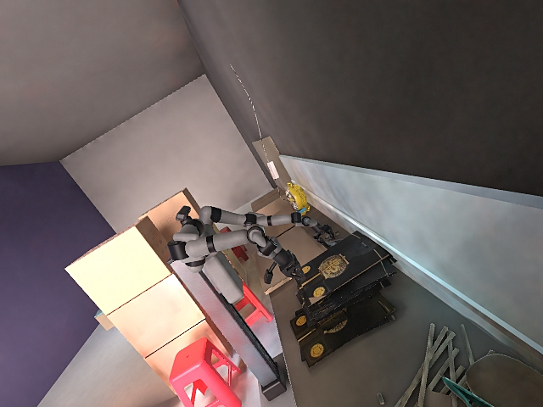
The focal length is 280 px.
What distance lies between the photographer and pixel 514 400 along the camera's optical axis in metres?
0.60

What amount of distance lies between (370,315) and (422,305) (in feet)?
0.60

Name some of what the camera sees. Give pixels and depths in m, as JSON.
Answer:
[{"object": "stacked cartons", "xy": [113, 279], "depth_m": 2.095}, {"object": "red plastic stool", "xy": [203, 371], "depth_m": 1.832}, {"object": "long thin stick", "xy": [404, 401], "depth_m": 0.710}]

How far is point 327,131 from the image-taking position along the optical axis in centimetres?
112.6

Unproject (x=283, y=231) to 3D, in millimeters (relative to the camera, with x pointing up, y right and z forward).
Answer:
(-221, 99, 2208)

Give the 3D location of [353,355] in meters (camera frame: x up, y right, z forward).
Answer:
(-0.514, 0.276, 0.929)

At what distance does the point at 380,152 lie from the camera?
0.81m

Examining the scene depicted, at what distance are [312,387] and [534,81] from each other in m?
0.96

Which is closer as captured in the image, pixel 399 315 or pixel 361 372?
pixel 361 372

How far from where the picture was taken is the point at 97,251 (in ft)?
6.70

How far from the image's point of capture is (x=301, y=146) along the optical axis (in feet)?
5.55

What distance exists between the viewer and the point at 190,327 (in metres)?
2.27

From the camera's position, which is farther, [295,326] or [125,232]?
[125,232]

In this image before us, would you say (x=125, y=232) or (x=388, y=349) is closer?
(x=388, y=349)

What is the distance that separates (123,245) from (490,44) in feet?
7.45

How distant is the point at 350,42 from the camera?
646 millimetres

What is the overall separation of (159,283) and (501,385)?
6.850 feet

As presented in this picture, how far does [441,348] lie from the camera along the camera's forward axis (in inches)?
30.98
